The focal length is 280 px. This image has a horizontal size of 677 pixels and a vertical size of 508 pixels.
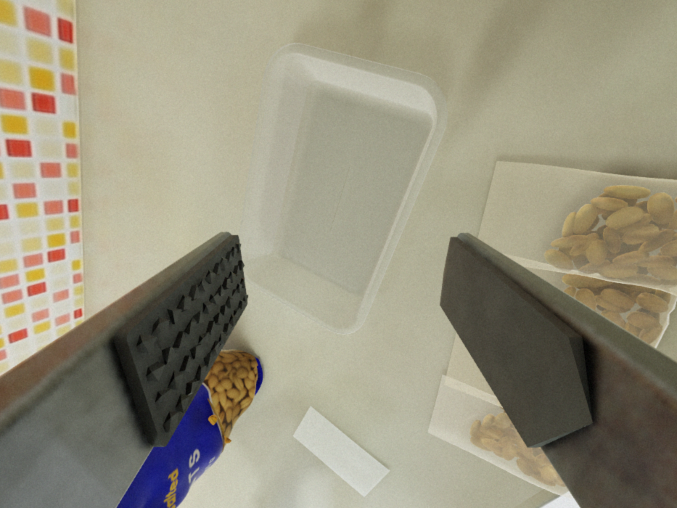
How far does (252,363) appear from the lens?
30.5 cm

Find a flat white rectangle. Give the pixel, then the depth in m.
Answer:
(320, 439), 0.301 m

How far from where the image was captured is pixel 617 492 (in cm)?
3.6

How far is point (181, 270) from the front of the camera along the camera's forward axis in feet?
0.199

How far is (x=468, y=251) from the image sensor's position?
0.075 m

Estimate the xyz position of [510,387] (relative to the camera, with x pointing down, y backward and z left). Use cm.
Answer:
(2.6, -5.5, -3.4)

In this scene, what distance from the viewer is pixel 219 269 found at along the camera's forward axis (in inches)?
2.80

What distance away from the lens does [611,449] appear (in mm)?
37

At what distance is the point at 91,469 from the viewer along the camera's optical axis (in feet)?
0.123

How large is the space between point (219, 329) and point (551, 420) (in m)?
0.071

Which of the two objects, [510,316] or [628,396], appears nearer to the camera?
[628,396]

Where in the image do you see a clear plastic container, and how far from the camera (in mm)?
(313,261), 244 mm

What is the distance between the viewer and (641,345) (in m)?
0.038

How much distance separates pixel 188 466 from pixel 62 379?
0.275m

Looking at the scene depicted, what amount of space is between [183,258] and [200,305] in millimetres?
12

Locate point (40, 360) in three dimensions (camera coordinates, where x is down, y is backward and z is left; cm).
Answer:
(1.3, -3.5, 3.7)

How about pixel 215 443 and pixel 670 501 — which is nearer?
pixel 670 501

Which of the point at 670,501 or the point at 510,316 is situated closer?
the point at 670,501

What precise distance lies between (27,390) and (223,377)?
281mm
